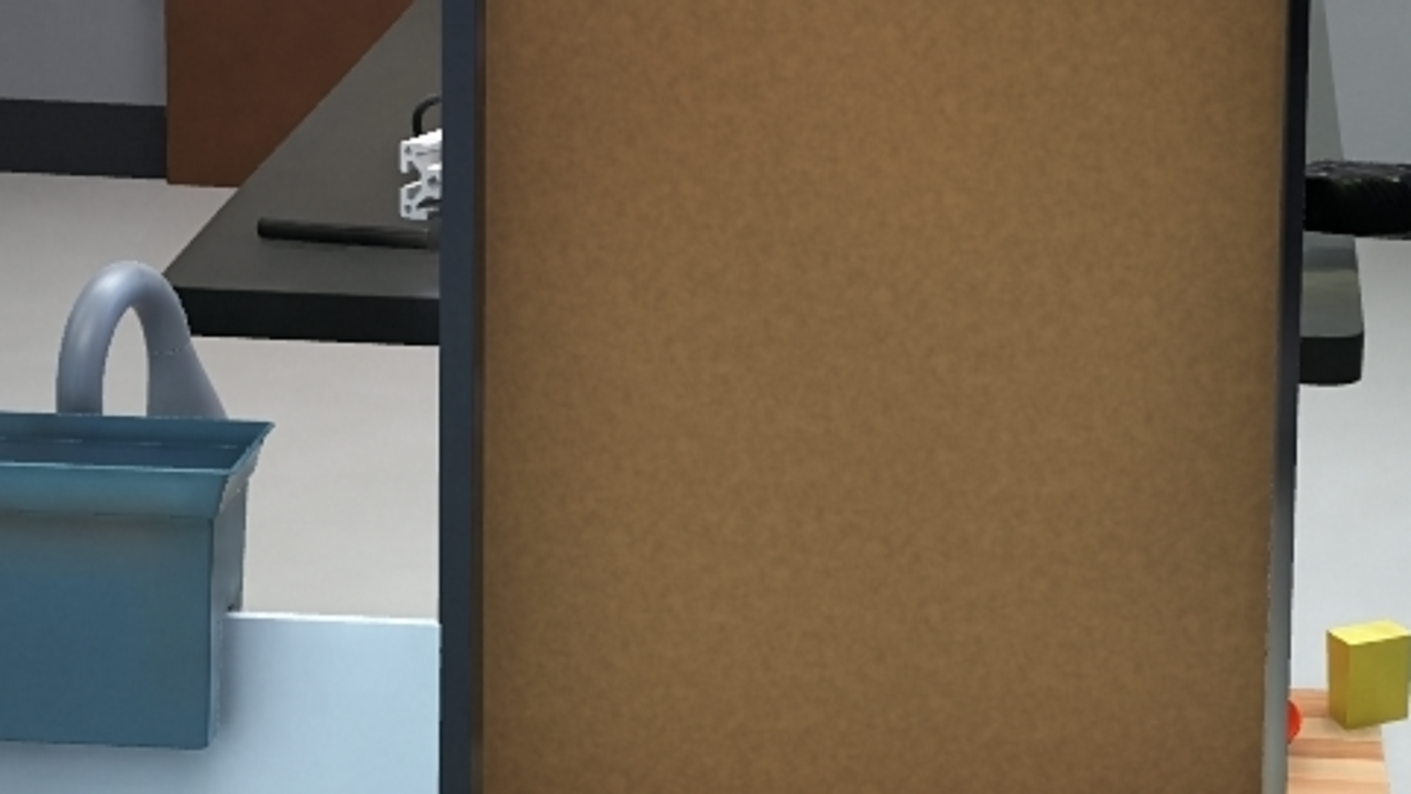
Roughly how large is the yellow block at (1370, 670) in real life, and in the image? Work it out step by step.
True size ≈ 4.6 cm
Edges: (1370, 624), (1370, 725)
Size in pixels = 725 - 624 = 101 px
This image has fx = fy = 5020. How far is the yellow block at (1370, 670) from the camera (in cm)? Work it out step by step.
Depth = focal length × true size / size in pixels = 5020 × 4.6 / 101 = 228.6 cm
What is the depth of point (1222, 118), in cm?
200.8
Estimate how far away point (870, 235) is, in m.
2.028
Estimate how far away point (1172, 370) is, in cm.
203.8
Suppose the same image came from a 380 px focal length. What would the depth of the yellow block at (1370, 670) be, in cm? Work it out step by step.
Depth = focal length × true size / size in pixels = 380 × 4.6 / 101 = 17.3 cm
